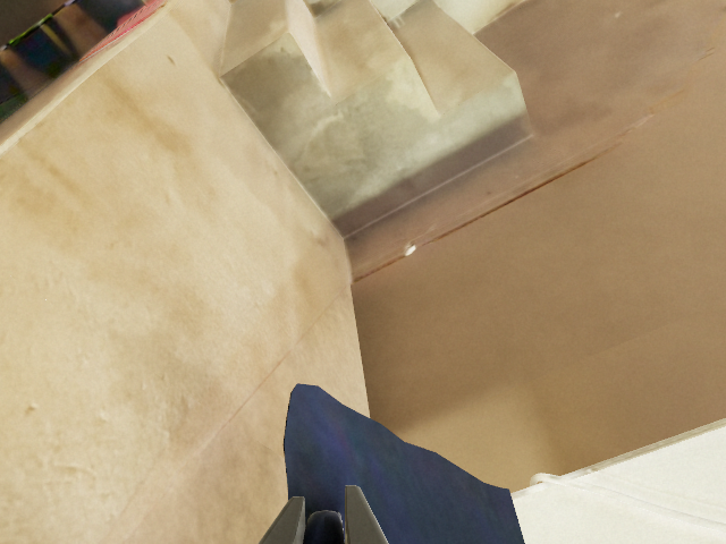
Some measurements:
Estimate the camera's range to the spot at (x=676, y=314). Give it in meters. Approximately 1.083 m
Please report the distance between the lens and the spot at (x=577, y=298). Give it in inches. Approximately 48.4 in
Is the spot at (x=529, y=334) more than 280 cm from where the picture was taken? No
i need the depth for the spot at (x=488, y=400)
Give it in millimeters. Approximately 1166 mm
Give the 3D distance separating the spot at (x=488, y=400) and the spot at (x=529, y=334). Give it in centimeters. Approximately 20.7 cm
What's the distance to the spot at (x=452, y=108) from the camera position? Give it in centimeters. Approximately 164.4 cm
